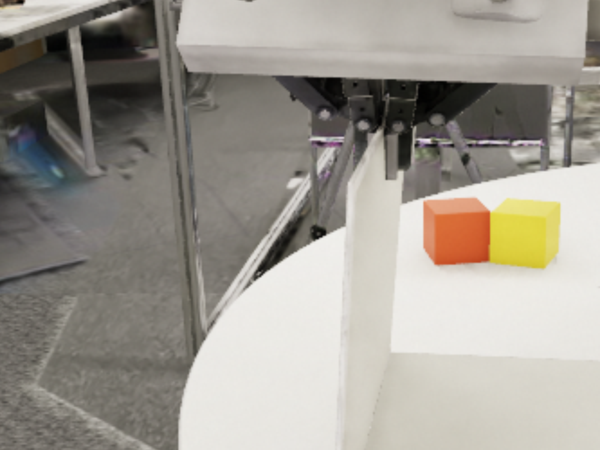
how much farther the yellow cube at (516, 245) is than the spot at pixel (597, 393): 0.305 m
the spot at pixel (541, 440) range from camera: 0.551 m
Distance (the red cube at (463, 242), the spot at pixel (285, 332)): 0.214 m
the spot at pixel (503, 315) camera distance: 0.807 m
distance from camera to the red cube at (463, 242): 0.918 m
